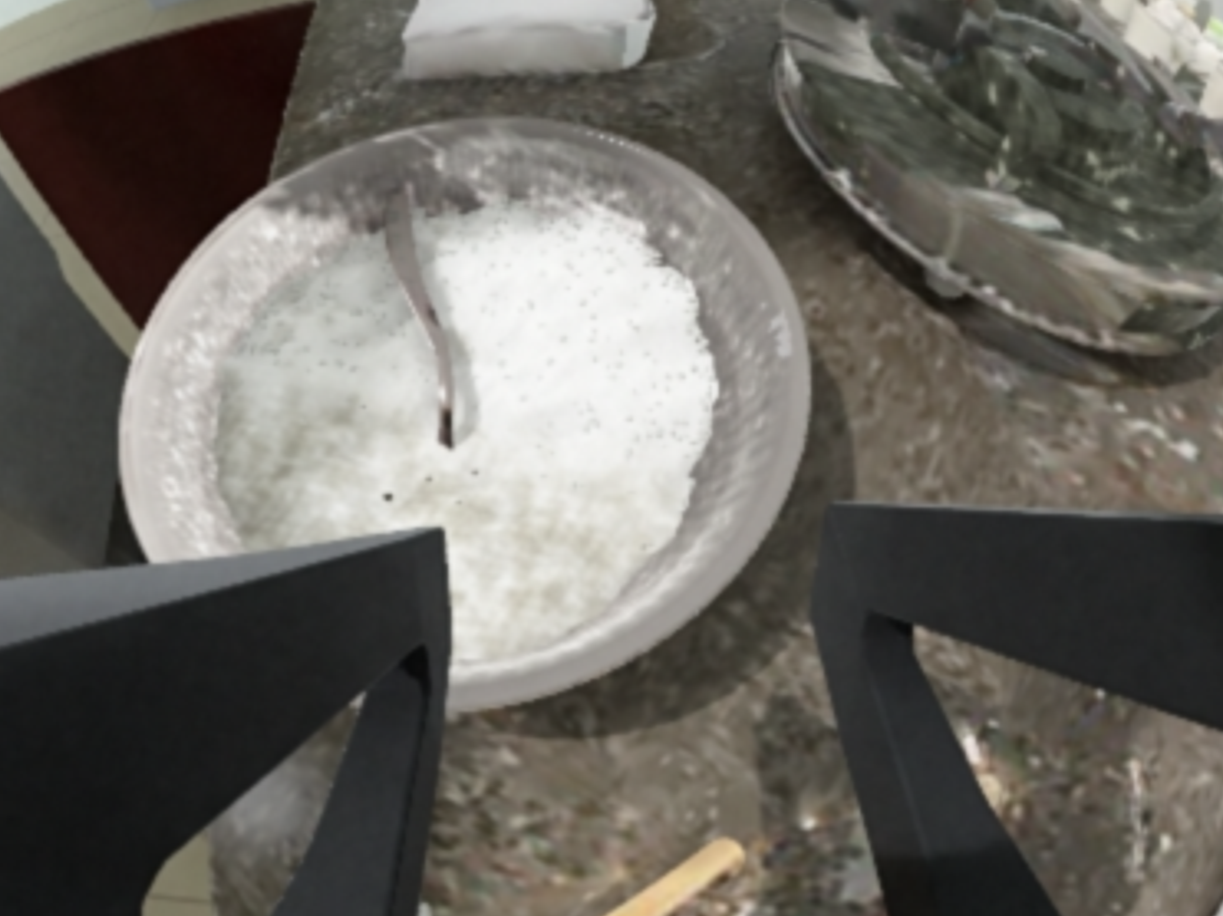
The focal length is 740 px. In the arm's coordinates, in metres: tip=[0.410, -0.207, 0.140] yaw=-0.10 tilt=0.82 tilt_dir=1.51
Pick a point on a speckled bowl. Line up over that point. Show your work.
Speckled bowl: pixel (585, 156)
Spot straight below the gripper: (608, 721)
Error right in the picture ≈ -0.004 m
Error up in the picture ≈ 0.162 m
Picture right, in the arm's axes = (cos(yaw), sin(yaw)) = (cos(-0.10), sin(-0.10)) = (0.995, -0.100)
Picture up, in the arm's axes = (-sin(yaw), cos(yaw)) = (0.100, 0.995)
Move = error right * picture right + error up * picture up = -0.004 * (0.995, -0.100) + 0.162 * (0.100, 0.995) = (0.012, 0.162) m
New position = tip + move = (0.410, -0.207) + (0.012, 0.162) = (0.422, -0.045) m
Length of the move = sqrt(0.012^2 + 0.162^2) = 0.162 m
Already lined up (within 0.02 m)? 0.162 >= 0.02, so no
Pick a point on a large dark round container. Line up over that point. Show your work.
Large dark round container: pixel (921, 93)
Spot straight below the gripper: (608, 721)
Error right in the picture ≈ 0.117 m
Error up in the picture ≈ 0.193 m
Picture right, in the arm's axes = (cos(yaw), sin(yaw)) = (cos(-0.10), sin(-0.10)) = (0.995, -0.100)
Picture up, in the arm's axes = (-sin(yaw), cos(yaw)) = (0.100, 0.995)
Move = error right * picture right + error up * picture up = 0.117 * (0.995, -0.100) + 0.193 * (0.100, 0.995) = (0.136, 0.180) m
New position = tip + move = (0.410, -0.207) + (0.136, 0.180) = (0.546, -0.027) m
Length of the move = sqrt(0.136^2 + 0.180^2) = 0.226 m
Already lined up (within 0.02 m)? 0.226 >= 0.02, so no
